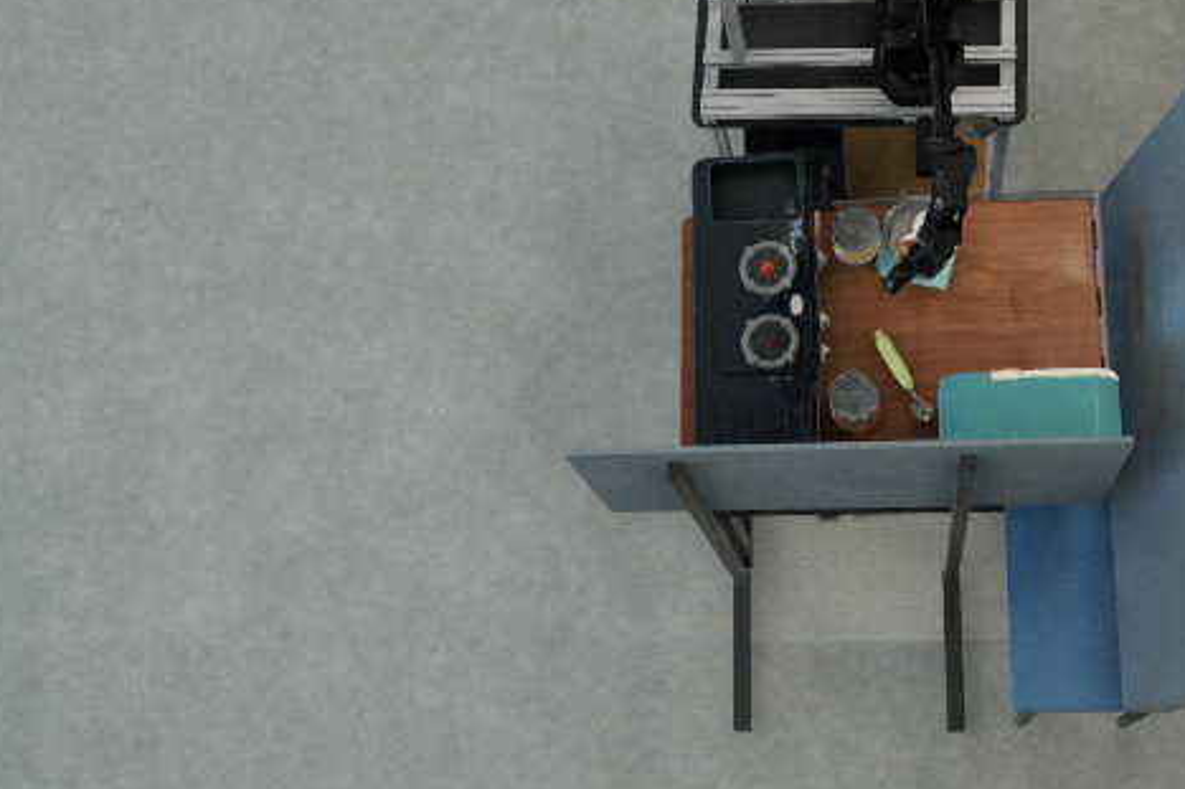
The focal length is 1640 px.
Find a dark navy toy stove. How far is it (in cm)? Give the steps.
Location: (775, 257)
Edges: (692, 300), (816, 298)
Apparent size = √((816 − 692)² + (300 − 298)²) = 124 px
Actual size ≈ 17.5 cm
Depth = focal length × actual size ÷ apparent size = 1640 × 17.5 ÷ 124 = 231.5 cm
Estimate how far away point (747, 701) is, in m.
2.884
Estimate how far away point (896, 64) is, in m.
2.321
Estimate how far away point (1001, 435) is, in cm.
210.0
